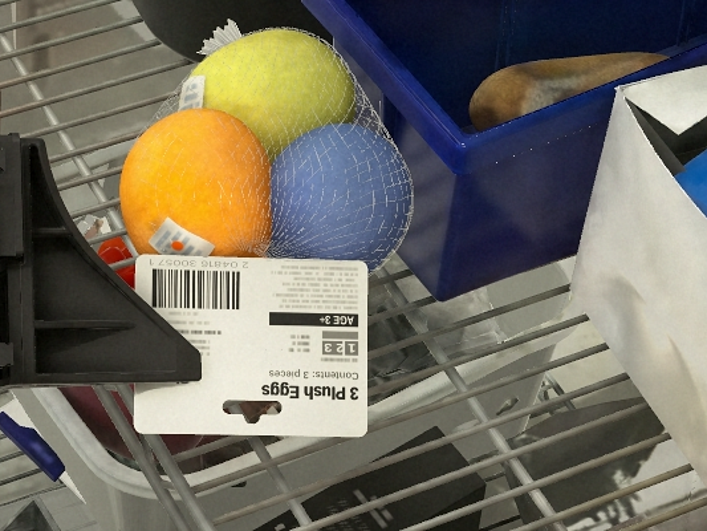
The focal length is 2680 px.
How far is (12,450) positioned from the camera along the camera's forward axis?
215.3 centimetres

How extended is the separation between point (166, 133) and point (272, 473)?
169 mm

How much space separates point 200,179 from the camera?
1135 mm

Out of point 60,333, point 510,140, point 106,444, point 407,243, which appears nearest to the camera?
point 60,333

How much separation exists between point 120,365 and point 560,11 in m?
0.360

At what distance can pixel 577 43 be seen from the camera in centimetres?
138.1

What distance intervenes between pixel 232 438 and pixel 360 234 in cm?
13.1

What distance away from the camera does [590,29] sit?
1.380 metres

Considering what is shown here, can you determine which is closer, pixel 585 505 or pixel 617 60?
pixel 585 505

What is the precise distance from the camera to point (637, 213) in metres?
1.209

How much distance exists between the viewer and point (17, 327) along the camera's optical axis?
1.081 meters

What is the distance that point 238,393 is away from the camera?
1.130 metres

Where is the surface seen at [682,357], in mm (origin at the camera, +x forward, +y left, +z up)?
(1211, -149, -42)

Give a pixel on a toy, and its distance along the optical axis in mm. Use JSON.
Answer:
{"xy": [263, 138], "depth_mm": 1191}

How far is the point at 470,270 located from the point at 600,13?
0.181 m

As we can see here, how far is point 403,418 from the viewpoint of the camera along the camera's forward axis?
1.240 meters

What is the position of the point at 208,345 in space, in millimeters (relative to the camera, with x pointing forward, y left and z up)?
(1128, 61, -34)

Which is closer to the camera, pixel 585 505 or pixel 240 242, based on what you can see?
pixel 240 242
